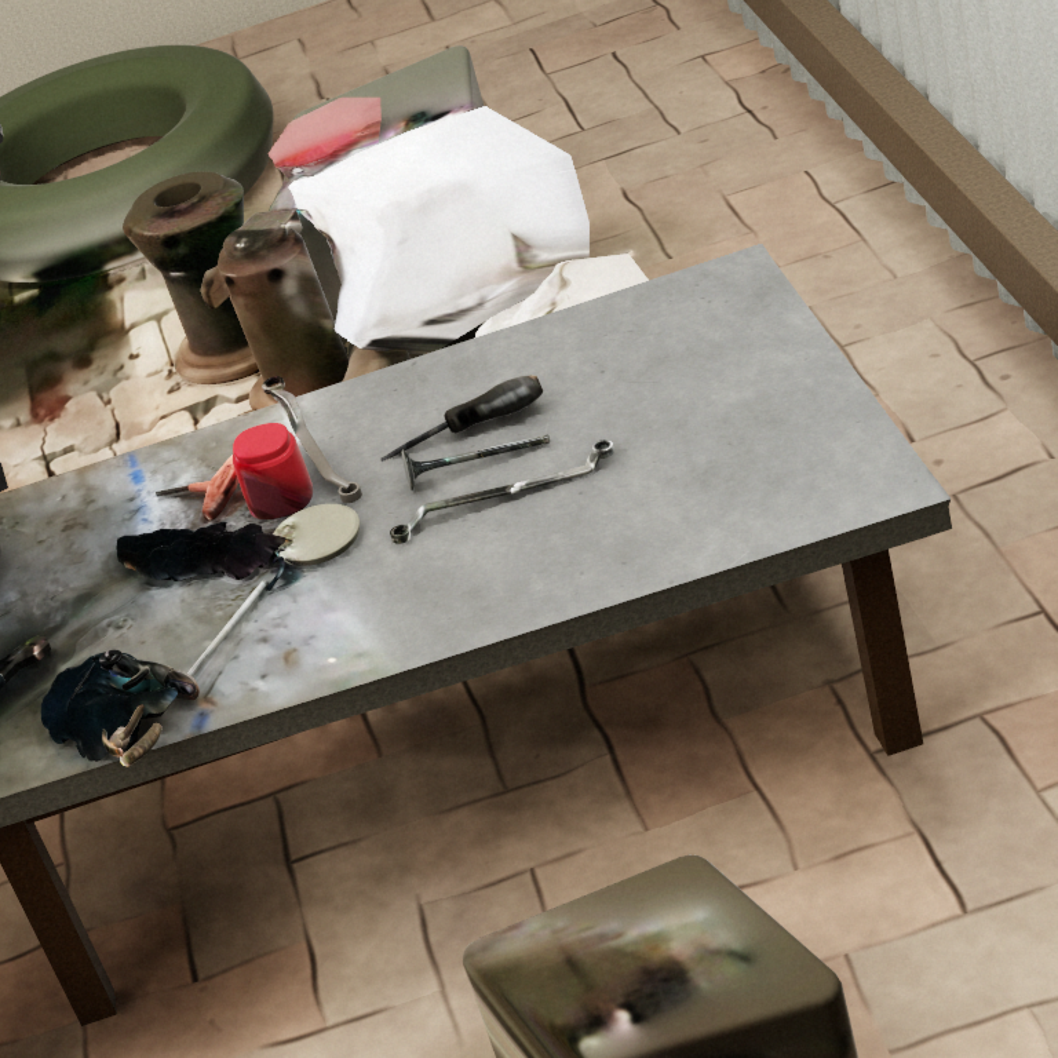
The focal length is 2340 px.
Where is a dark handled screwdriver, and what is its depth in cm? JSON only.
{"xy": [513, 402], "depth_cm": 221.2}
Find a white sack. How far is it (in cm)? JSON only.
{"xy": [449, 216], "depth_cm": 293.7}
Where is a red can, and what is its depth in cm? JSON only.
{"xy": [285, 480], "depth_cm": 218.5}
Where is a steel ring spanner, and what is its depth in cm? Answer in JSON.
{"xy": [571, 473], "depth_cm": 212.5}
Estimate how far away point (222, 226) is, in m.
3.021
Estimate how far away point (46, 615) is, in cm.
218.6
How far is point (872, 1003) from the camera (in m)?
1.929
